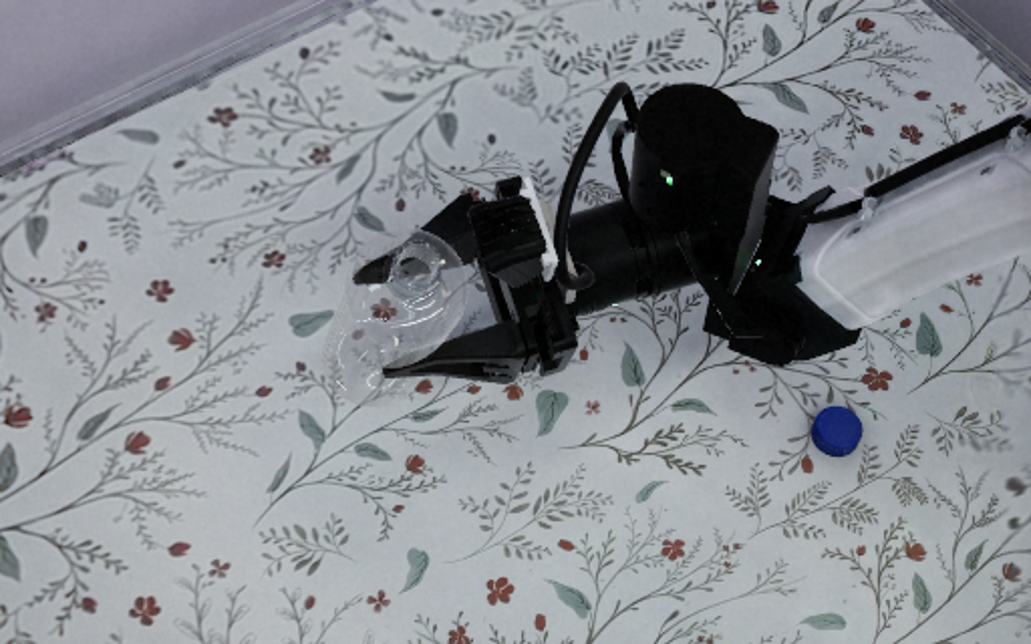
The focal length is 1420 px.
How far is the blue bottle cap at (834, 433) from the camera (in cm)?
86.3
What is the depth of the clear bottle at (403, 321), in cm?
77.2
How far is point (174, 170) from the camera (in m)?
0.95
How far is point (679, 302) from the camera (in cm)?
92.1
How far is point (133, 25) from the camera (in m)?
0.96
